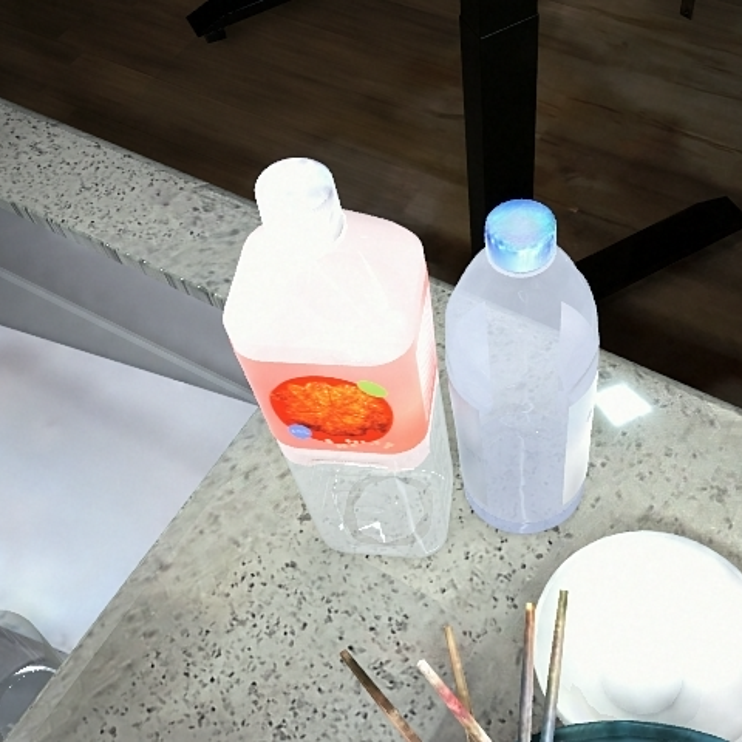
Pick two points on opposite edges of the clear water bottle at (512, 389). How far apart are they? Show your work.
Actual span ≈ 7.7 cm
Opposite edges: (450, 389), (596, 389)
Span in pixels = 596 − 450 = 146 px
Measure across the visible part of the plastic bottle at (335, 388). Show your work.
Actual span ≈ 9.8 cm
Opposite edges: (256, 399), (438, 375)
Span in pixels = √((438 − 256)² + (399 − 375)²) = 184 px
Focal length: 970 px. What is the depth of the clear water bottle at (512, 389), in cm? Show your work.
Depth = focal length × actual span / span in pixels = 970 × 7.7 / 146 = 51.2 cm
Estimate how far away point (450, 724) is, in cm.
56.4
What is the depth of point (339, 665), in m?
0.588
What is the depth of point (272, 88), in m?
2.171
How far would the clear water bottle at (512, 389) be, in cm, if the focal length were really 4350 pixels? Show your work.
Depth = focal length × actual span / span in pixels = 4350 × 7.7 / 146 = 229.4 cm
